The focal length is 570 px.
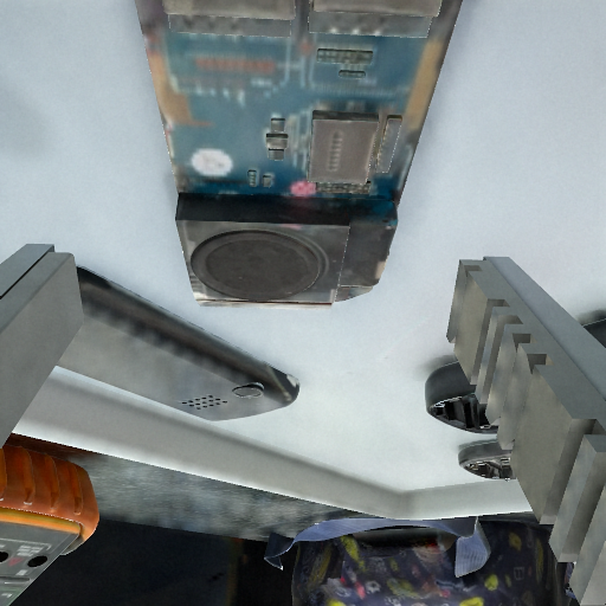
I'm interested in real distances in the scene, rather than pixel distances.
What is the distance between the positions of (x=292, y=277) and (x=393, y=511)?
27.4 centimetres

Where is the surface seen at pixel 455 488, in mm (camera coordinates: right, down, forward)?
(90, 109, 334)

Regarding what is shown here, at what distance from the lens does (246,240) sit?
0.317 feet

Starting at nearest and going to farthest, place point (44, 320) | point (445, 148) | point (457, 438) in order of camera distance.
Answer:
point (44, 320) → point (445, 148) → point (457, 438)

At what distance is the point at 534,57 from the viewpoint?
0.077 metres

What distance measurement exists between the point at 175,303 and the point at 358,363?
61 millimetres

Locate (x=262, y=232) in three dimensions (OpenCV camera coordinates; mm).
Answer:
(-7, -12, 95)

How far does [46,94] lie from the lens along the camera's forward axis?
8.3 cm

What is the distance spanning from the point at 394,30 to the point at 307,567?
53.4 centimetres

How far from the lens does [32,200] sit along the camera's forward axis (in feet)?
0.343

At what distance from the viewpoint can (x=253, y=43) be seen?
0.071 meters

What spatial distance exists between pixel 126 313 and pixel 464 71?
90 mm

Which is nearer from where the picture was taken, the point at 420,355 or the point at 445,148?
the point at 445,148

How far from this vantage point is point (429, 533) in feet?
1.570

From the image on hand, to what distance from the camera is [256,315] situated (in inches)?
5.69

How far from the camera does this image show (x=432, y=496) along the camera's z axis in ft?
1.121

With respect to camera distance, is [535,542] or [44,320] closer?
[44,320]
